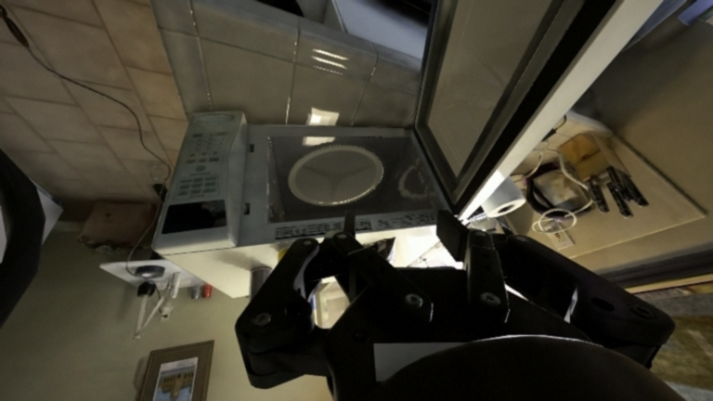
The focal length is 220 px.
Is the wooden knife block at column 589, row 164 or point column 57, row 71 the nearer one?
Closer: the wooden knife block at column 589, row 164
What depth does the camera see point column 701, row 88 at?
Roughly 662 millimetres from the viewpoint.
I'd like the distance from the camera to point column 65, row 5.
About 912 millimetres from the camera.
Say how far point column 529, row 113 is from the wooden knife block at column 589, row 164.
Looks like 817 millimetres.
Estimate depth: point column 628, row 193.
It's about 622 millimetres away.
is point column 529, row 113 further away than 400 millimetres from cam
nope
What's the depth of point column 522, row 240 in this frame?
It's about 113 millimetres away.
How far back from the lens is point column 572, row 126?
733 millimetres, roughly.
